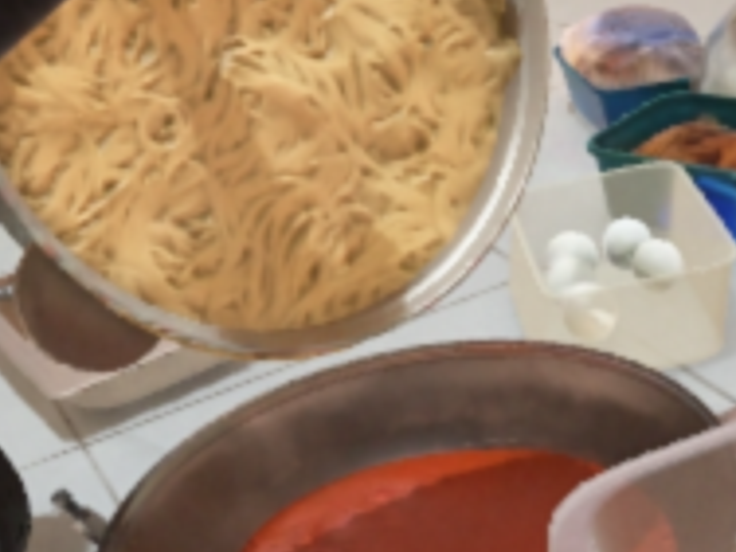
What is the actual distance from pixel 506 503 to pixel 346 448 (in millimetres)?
127

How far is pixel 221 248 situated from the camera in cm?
65.4

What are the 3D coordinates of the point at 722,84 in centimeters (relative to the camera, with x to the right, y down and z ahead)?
(33.0, -17.9, 134.1)

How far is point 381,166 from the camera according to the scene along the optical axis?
700 millimetres

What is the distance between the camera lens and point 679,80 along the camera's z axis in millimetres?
1407

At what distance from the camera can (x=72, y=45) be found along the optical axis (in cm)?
63.0

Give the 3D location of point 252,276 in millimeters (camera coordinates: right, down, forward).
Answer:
(-52, 0, 661)

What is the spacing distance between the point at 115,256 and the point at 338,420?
1.156 ft

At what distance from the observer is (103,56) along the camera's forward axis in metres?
0.637

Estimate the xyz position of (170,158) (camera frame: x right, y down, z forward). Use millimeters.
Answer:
(-86, -51, 646)

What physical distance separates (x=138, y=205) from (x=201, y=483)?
316 millimetres

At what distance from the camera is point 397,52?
27.26 inches

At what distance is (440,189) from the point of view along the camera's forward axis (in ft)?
2.308

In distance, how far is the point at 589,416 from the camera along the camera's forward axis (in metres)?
0.907

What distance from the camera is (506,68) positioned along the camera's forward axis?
28.02 inches
